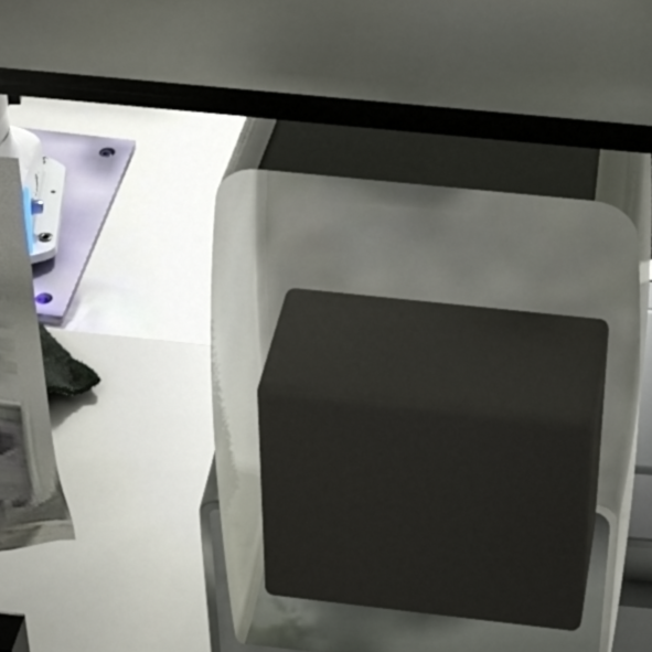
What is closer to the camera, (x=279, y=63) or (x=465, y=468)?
(x=279, y=63)

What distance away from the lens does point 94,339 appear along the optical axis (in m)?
2.28

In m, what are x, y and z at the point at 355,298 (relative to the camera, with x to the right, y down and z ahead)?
(0.018, -0.017, 1.589)

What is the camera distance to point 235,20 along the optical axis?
56.53 inches

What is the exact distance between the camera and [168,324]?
2.58m

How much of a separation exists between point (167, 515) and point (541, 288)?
0.59 metres

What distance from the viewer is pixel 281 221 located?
1605 millimetres

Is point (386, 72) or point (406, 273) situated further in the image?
point (406, 273)

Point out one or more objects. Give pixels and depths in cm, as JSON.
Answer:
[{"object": "dark grey box", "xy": [374, 459], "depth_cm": 154.4}]

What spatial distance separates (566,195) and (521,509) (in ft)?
0.78

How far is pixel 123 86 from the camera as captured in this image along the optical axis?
1397 millimetres

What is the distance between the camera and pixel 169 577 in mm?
2056

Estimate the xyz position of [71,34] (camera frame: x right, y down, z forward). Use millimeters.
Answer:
(-140, -160, 1427)

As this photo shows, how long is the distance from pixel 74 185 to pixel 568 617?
125.7cm

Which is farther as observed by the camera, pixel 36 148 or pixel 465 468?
pixel 36 148

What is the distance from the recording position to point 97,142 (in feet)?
9.18

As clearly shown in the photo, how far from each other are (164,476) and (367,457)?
62.5 cm

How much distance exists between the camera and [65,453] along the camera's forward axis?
216.9 cm
